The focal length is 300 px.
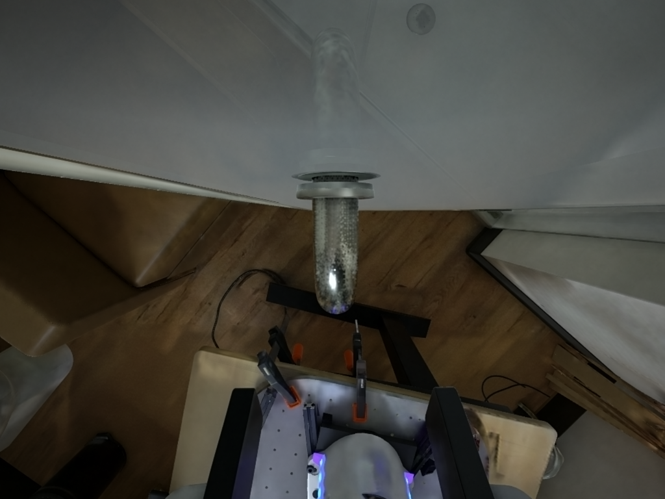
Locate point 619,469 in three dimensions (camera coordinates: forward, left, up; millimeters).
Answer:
(1064, -1007, -772)

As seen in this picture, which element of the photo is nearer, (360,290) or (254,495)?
(254,495)

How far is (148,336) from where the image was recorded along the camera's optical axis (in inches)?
52.99

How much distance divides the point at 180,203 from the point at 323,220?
80.6 centimetres

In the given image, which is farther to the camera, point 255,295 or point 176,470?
point 255,295

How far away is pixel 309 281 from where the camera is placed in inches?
51.83

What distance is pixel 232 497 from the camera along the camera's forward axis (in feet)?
0.249

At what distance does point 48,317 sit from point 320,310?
0.805 meters

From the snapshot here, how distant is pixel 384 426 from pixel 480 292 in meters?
0.962

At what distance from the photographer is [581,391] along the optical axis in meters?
1.220

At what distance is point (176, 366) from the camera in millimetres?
1363

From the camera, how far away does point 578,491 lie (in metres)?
1.112

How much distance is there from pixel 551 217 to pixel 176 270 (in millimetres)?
1228

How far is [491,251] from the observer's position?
3.696ft

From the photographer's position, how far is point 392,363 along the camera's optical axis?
891 mm

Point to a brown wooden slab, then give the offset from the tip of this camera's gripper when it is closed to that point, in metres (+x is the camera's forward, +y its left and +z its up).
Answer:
(638, 418), offset (0.876, -0.992, -0.497)

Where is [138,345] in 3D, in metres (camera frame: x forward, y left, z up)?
(1.351, 0.864, -0.430)

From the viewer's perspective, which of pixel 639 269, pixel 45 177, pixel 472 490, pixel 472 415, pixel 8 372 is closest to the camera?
pixel 472 490

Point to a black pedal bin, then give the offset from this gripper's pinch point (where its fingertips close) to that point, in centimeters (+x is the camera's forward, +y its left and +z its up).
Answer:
(96, 462), offset (117.6, 100.6, -85.4)
